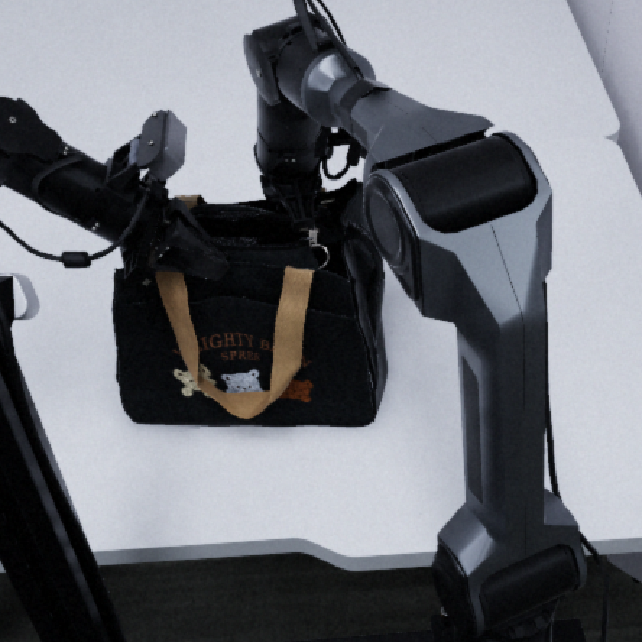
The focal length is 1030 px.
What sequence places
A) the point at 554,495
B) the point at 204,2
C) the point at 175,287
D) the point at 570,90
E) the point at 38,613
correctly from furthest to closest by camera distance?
the point at 204,2 > the point at 570,90 > the point at 175,287 > the point at 554,495 > the point at 38,613

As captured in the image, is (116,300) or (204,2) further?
(204,2)

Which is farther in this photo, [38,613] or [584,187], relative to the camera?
[584,187]

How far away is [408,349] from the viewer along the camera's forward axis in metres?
1.11

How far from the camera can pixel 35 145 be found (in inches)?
32.64

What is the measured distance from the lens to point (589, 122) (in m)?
1.38

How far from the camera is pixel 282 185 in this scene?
3.027 ft

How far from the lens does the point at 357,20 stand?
1599 mm

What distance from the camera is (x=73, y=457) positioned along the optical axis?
40.79 inches

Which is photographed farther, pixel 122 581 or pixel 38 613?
pixel 122 581

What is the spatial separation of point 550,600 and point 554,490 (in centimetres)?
8.2

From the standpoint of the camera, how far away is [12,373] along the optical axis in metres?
0.53

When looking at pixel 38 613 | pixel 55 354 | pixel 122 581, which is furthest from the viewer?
pixel 122 581

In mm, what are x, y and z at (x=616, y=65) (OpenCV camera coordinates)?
(420, -362, 1454)

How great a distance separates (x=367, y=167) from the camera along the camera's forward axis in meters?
0.62

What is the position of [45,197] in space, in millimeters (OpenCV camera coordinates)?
(-229, -103, 850)

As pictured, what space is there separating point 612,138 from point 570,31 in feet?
0.87

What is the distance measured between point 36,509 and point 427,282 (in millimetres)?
255

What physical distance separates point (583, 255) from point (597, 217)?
7.2cm

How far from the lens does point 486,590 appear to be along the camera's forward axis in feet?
2.33

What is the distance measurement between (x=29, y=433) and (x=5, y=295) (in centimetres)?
7.7

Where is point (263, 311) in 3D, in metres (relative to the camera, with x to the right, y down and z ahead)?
(-0.053, -0.009, 0.949)

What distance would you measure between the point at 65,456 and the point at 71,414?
0.05 m
